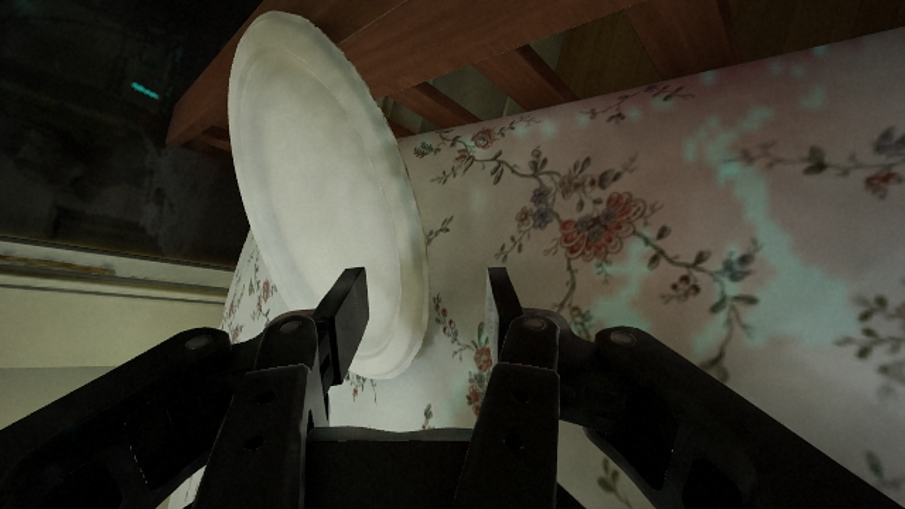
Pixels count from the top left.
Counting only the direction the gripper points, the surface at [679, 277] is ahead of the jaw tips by two centimetres.
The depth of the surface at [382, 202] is twenty-one centimetres.
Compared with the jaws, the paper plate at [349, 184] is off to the left.
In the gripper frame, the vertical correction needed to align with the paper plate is two centimetres up.
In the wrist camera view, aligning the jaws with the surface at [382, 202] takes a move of three centimetres left and one centimetre up.
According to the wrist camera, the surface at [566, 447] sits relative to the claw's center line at nine centimetres down.
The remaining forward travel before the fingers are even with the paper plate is eleven centimetres.
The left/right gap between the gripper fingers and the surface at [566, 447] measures six centimetres right.
